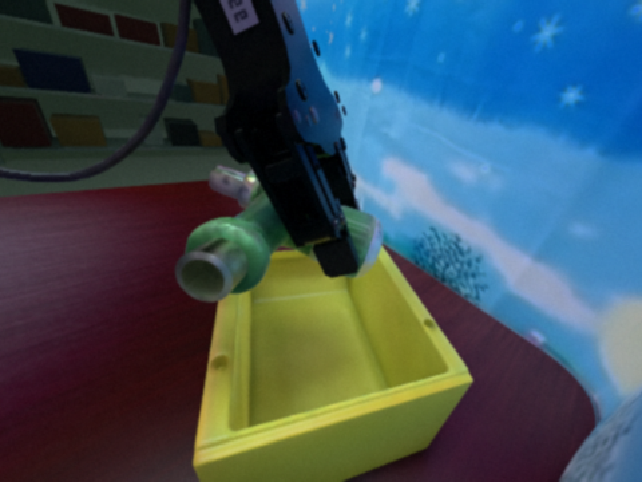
What is the distance between the camera and the spot at pixel (345, 256)? [inches]
=> 5
The spot at pixel (262, 54) — depth? [inches]
=> 4
What's the distance from my viewpoint to the spot at pixel (288, 91)? [inches]
=> 3
